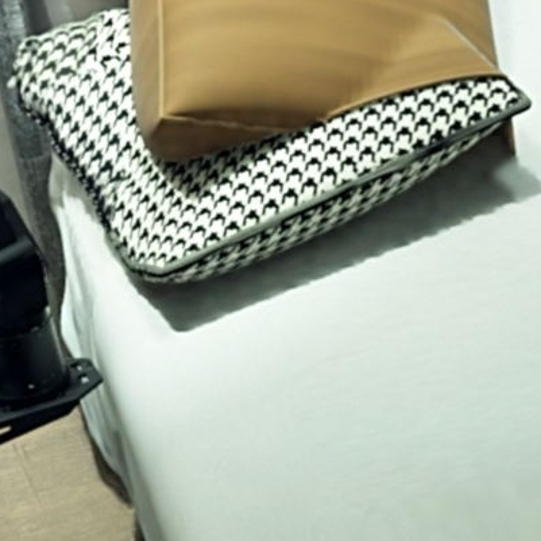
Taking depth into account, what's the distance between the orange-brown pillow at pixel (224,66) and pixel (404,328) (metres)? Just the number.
0.36
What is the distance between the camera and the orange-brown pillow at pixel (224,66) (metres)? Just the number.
3.38
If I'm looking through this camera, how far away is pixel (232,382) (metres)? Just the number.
3.23
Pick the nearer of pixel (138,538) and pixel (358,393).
pixel (358,393)
